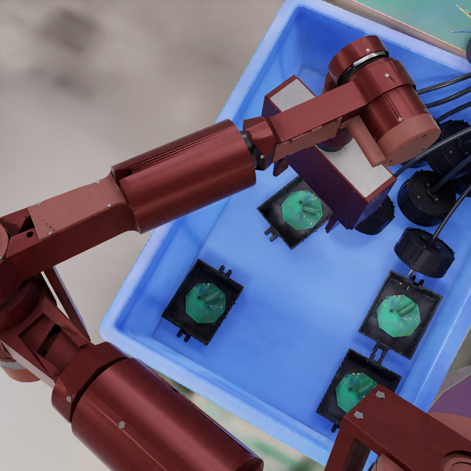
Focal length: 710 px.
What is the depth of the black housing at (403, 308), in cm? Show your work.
True span ≈ 9.8 cm
Opposite edges: (381, 350), (417, 283)
Apparent span = √((417 − 381)² + (350 − 283)²) = 76 px
Distance = focal length × true span ÷ apparent span = 710 × 9.8 ÷ 76 = 91.6 cm
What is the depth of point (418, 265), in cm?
87.0
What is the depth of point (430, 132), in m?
0.576
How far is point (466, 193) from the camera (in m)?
0.852
